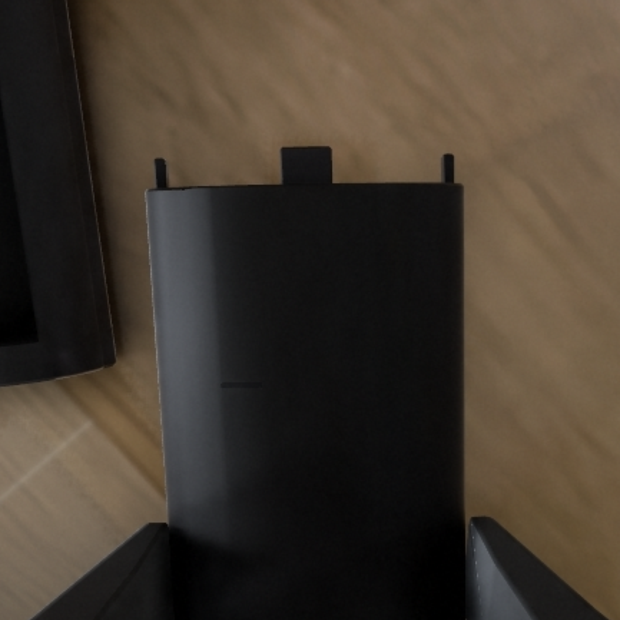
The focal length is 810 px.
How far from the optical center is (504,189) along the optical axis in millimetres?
151

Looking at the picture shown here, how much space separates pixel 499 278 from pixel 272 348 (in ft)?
0.230

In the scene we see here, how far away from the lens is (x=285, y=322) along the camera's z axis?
9.7 centimetres

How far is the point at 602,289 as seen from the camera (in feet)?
0.503

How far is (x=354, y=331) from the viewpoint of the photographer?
97 mm

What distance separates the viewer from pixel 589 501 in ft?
0.520

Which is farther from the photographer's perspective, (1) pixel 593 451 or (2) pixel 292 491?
(1) pixel 593 451

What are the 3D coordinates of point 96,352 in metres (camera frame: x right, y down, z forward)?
(-0.038, 0.008, 0.149)

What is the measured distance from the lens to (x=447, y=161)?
0.339 ft

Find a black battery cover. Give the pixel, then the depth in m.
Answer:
(302, 287), 0.096 m

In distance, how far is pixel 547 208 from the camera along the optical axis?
0.497 ft

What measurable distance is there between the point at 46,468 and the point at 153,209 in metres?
0.079

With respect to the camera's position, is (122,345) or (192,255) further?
(122,345)

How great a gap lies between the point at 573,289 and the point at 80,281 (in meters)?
0.091

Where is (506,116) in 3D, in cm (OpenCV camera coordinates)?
(3.6, -3.6, 15.0)

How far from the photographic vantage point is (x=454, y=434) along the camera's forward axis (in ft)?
0.342

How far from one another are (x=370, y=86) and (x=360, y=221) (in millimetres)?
62
